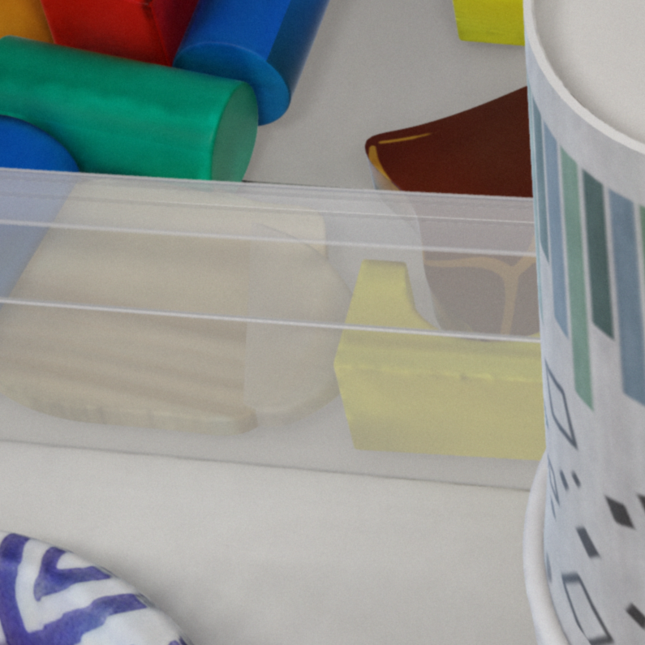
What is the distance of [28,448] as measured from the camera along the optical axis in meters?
0.725

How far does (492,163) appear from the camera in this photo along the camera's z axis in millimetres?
733

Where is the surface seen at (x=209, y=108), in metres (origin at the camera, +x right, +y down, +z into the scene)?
(-0.026, -0.048, 0.738)

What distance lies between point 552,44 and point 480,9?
0.401 m

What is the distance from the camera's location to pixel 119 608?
0.644 meters

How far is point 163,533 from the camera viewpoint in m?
0.704

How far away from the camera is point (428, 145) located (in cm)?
73.9

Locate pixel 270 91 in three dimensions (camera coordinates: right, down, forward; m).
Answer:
(-0.012, -0.054, 0.757)

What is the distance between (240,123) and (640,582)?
0.354 m

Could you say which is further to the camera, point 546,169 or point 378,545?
point 378,545

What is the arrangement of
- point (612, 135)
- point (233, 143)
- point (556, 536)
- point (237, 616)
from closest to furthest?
1. point (612, 135)
2. point (556, 536)
3. point (237, 616)
4. point (233, 143)

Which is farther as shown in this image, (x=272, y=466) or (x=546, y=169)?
(x=272, y=466)

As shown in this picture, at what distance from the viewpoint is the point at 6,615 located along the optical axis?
662 mm

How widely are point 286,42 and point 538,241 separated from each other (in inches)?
14.67

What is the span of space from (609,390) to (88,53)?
38.8 centimetres

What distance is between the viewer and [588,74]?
36.3cm

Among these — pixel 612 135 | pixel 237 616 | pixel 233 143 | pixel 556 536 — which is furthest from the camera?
pixel 233 143

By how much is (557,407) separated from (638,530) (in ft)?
0.060

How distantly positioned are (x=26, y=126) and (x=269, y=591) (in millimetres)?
127

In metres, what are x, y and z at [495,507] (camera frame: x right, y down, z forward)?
(0.037, 0.039, 0.694)

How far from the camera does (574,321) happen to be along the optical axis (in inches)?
15.06

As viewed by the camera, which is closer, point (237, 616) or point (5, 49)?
point (237, 616)

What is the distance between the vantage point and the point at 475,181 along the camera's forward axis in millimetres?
730
